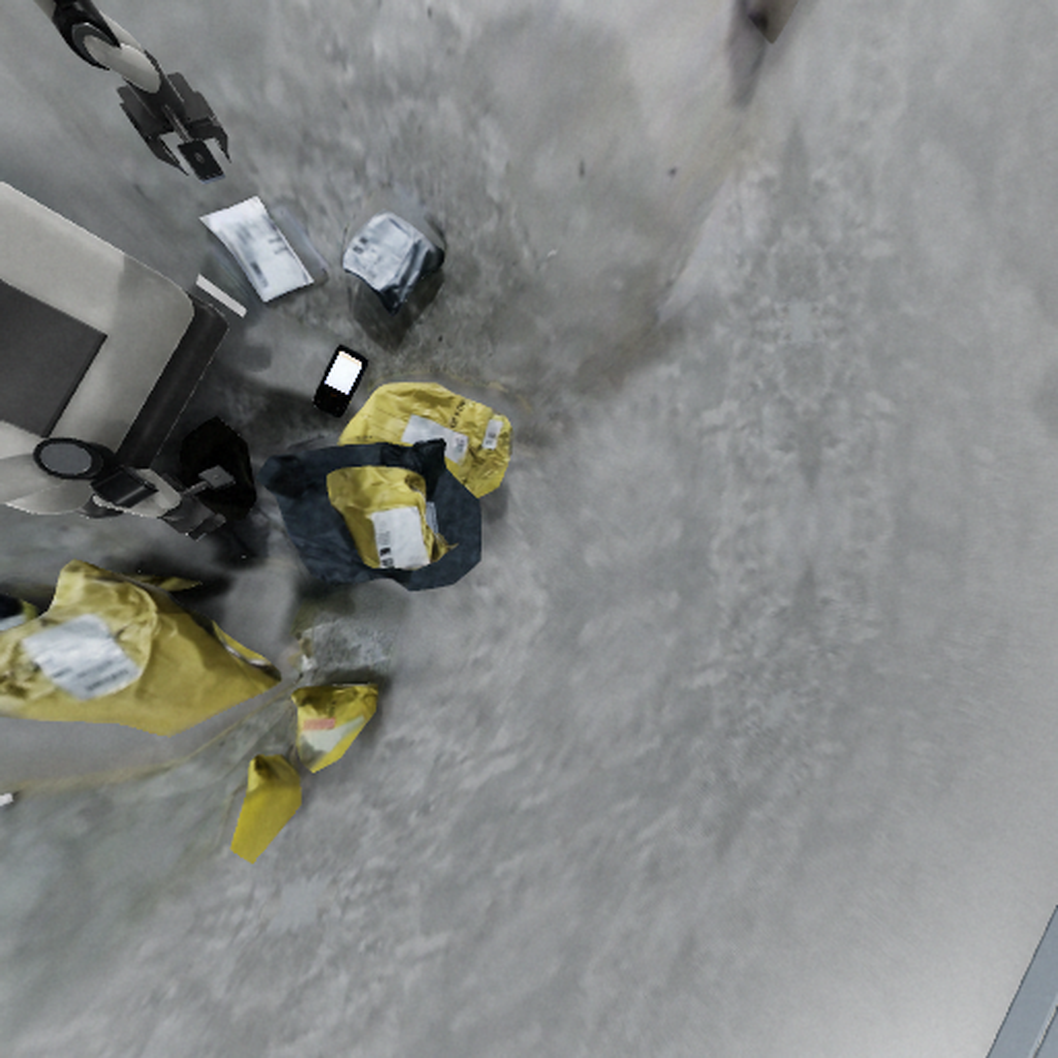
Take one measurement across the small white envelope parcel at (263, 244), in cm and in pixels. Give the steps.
Real span ≈ 11.4 cm
Opposite edges: (238, 262), (280, 233)
Apparent span = √((280 − 238)² + (262 − 233)²) = 51 px
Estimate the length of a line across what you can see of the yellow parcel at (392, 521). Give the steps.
Real span ≈ 23.0 cm
Opposite edges: (364, 467), (417, 568)
Apparent span = √((417 − 364)² + (568 − 467)²) = 114 px
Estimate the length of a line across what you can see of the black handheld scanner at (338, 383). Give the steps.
Real span ≈ 16.9 cm
Opposite edges: (324, 412), (355, 351)
Apparent span = √((355 − 324)² + (412 − 351)²) = 68 px
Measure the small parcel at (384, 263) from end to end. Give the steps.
Real span ≈ 17.5 cm
Opposite edges: (365, 285), (416, 229)
Apparent span = √((416 − 365)² + (285 − 229)²) = 76 px
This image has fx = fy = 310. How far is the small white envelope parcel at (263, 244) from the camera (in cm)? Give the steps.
Distance = focal length × real span ÷ apparent span = 310 × 11.4 ÷ 51 = 69.3 cm
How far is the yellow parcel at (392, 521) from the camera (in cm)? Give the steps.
Distance = focal length × real span ÷ apparent span = 310 × 23.0 ÷ 114 = 62.5 cm
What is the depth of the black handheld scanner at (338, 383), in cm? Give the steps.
Distance = focal length × real span ÷ apparent span = 310 × 16.9 ÷ 68 = 77.0 cm
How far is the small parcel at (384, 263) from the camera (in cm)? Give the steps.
Distance = focal length × real span ÷ apparent span = 310 × 17.5 ÷ 76 = 71.4 cm
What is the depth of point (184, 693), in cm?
66.1
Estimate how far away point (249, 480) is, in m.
0.735
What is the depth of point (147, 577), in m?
0.693
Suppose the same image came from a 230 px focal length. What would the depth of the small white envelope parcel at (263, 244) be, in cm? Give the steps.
Distance = focal length × real span ÷ apparent span = 230 × 11.4 ÷ 51 = 51.4 cm
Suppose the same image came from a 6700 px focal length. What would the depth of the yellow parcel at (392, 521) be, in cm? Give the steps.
Distance = focal length × real span ÷ apparent span = 6700 × 23.0 ÷ 114 = 1351.8 cm
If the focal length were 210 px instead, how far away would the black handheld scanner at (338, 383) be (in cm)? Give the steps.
Distance = focal length × real span ÷ apparent span = 210 × 16.9 ÷ 68 = 52.2 cm
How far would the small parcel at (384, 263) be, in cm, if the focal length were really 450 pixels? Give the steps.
Distance = focal length × real span ÷ apparent span = 450 × 17.5 ÷ 76 = 103.6 cm
